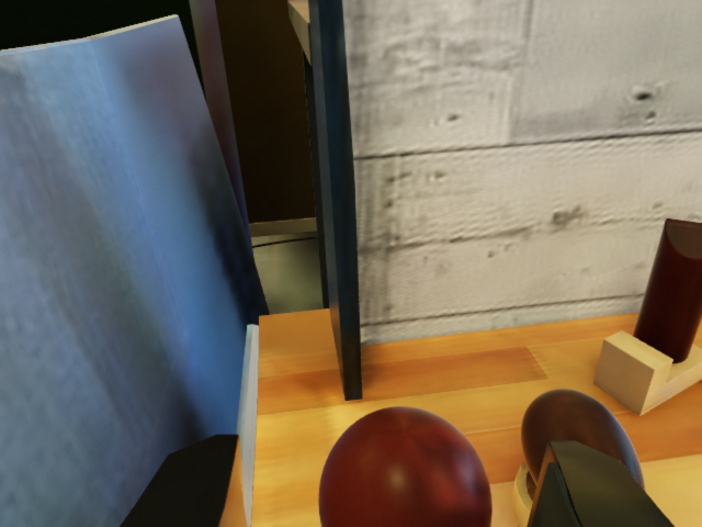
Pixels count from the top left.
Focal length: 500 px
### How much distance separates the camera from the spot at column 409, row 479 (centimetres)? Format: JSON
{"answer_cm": 7.8}

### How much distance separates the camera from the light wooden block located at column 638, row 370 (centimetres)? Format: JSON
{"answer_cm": 24.8}

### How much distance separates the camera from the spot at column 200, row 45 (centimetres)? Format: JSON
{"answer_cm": 80.6}

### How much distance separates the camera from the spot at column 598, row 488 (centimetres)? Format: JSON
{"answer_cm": 7.8}

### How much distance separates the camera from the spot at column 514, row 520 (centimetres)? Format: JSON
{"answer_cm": 20.9}

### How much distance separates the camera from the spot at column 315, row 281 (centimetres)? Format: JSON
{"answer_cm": 143.8}

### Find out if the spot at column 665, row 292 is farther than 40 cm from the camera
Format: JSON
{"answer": false}

